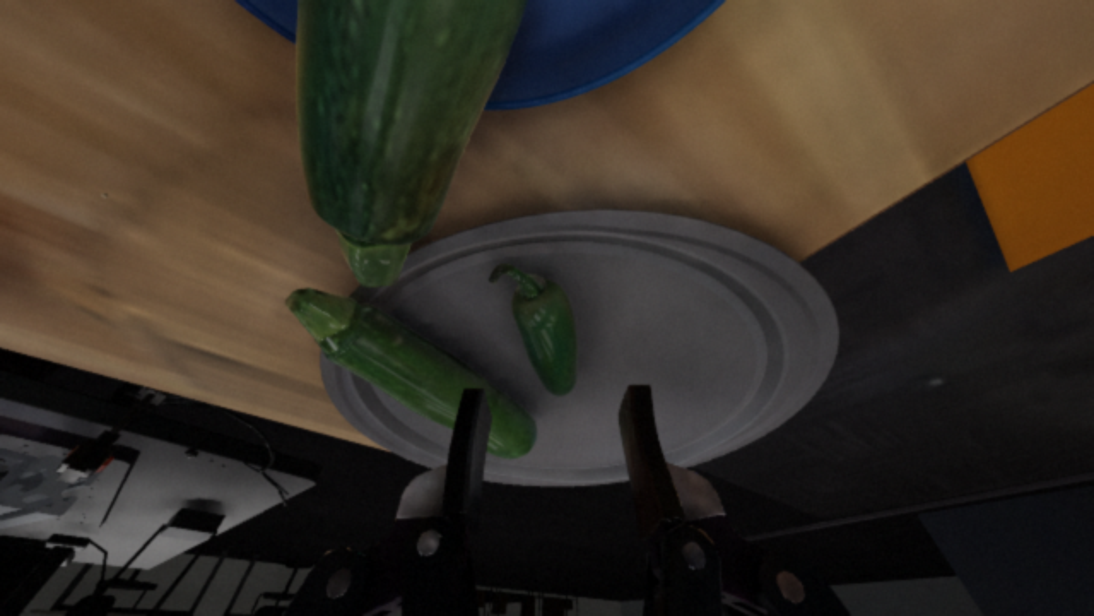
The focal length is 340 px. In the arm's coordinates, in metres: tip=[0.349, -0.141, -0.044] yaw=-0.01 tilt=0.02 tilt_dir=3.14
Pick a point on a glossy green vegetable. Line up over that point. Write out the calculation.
Glossy green vegetable: at (554, 349)
Spot straight below the gripper: (557, 297)
Gap right in the picture ≈ -0.001 m
Gap up in the picture ≈ -0.026 m
Picture right, in the arm's axes = (cos(yaw), sin(yaw)) = (cos(-0.01), sin(-0.01)) = (1.000, -0.010)
Picture up, in the arm's axes = (-sin(yaw), cos(yaw)) = (0.010, 1.000)
Move = gap right * picture right + gap up * picture up = -0.001 * (1.000, -0.010) + (-0.026) * (0.010, 1.000) = (-0.001, -0.026) m
Goal = tip + move = (0.349, -0.141) + (-0.001, -0.026) = (0.348, -0.167) m
Length of the move = sqrt((-0.001)^2 + (-0.026)^2) = 0.026 m
Lined up already (within 0.02 m)? 0.026 >= 0.02, so no
